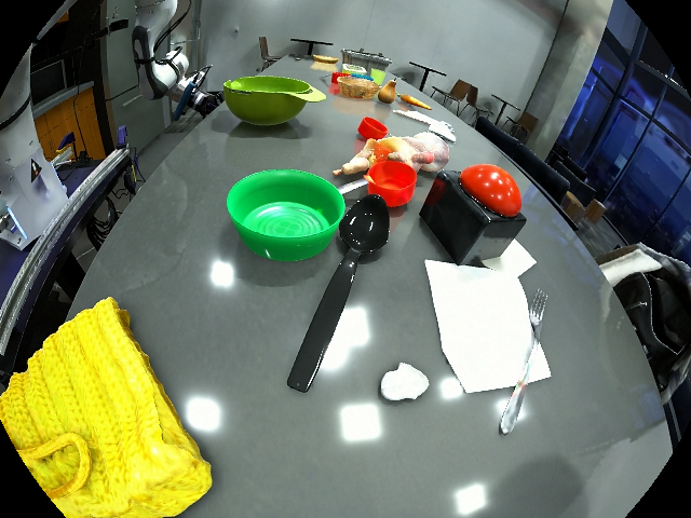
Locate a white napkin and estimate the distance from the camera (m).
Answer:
(473, 332), 0.244 m

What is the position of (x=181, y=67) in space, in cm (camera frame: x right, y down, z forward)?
(-49.1, -57.5, 53.0)

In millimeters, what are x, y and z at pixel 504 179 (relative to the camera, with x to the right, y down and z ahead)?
(188, -93, 260)

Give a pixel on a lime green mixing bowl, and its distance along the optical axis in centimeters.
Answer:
(262,104), 41.1 centimeters

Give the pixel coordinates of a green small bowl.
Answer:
[294,204]

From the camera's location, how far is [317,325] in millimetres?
210

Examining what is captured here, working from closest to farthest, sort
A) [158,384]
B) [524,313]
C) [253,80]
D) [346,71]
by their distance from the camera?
1. [158,384]
2. [524,313]
3. [253,80]
4. [346,71]

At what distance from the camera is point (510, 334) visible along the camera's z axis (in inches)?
9.88

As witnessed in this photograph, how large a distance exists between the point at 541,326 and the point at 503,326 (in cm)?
7.5

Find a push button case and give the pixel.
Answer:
(489, 209)

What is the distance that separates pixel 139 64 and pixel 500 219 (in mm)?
870

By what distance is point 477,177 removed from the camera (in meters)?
0.27

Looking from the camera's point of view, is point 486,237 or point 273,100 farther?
point 273,100

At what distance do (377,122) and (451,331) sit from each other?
0.49 m

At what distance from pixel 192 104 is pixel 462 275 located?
0.90 m

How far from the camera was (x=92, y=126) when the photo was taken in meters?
1.23

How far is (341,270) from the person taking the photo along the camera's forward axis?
236 millimetres

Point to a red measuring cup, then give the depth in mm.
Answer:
(398, 178), 389 mm

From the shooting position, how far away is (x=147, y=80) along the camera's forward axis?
1.487 ft

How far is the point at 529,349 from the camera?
0.790 ft

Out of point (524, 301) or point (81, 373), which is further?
point (524, 301)

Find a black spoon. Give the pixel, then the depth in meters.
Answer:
(365, 226), 0.302 meters

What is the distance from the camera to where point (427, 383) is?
192mm
